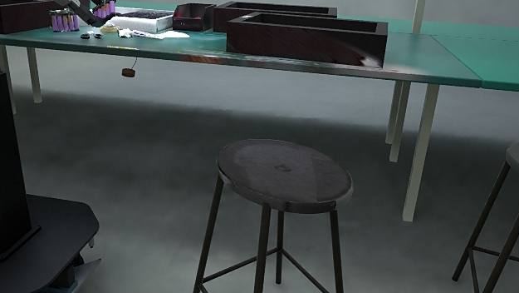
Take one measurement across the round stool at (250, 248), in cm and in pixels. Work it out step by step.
Actual size ≈ 38.8 cm
Edges: (202, 247), (340, 251)
Size in pixels = √((340 − 202)² + (251 − 247)²) = 138 px
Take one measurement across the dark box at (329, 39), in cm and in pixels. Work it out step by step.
Actual size ≈ 57.2 cm
Edges: (226, 28), (385, 45)
Size in pixels = √((385 − 226)² + (45 − 28)²) = 160 px
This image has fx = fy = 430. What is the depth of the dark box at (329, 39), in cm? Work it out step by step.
Depth = focal length × actual size / size in pixels = 430 × 57.2 / 160 = 153.7 cm
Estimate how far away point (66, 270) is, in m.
1.255
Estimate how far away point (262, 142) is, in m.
1.221
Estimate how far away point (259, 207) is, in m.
2.016
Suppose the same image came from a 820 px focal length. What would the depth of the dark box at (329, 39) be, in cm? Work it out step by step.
Depth = focal length × actual size / size in pixels = 820 × 57.2 / 160 = 293.1 cm
